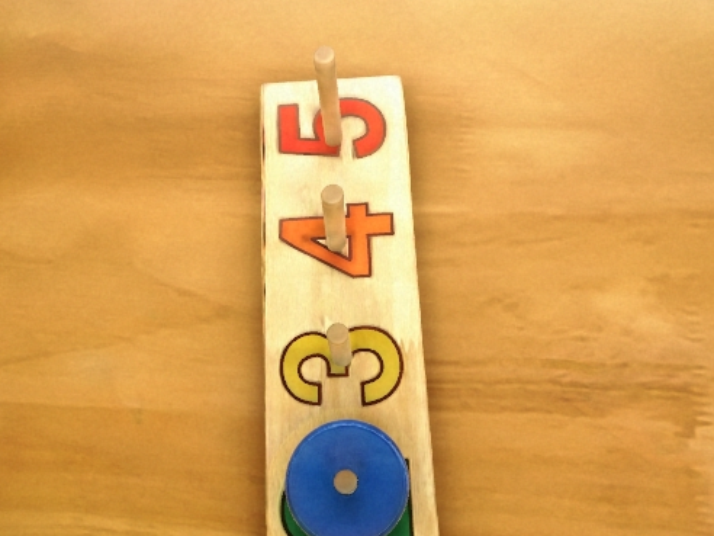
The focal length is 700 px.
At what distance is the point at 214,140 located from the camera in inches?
10.98

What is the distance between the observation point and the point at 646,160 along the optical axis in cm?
26.9

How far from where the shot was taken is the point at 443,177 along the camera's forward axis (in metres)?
0.270

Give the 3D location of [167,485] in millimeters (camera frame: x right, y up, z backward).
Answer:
(-64, -74, -239)

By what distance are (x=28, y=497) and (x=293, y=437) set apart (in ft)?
0.309

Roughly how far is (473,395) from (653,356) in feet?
0.212

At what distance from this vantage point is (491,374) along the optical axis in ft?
0.808

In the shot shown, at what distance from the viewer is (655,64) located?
0.282 m

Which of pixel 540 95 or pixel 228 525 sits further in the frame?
pixel 540 95

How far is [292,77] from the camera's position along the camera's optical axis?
0.286m

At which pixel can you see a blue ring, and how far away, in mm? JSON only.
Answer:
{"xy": [367, 458], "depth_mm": 217}

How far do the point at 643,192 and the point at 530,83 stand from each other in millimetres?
62

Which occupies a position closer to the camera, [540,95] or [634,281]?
[634,281]

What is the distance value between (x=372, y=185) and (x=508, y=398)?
9.0 centimetres

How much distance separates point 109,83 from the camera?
289 mm

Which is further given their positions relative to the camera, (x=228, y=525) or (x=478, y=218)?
(x=478, y=218)

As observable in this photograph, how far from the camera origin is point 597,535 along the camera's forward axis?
22.9 cm

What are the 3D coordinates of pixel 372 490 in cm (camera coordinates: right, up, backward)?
(0.5, -6.7, -21.4)
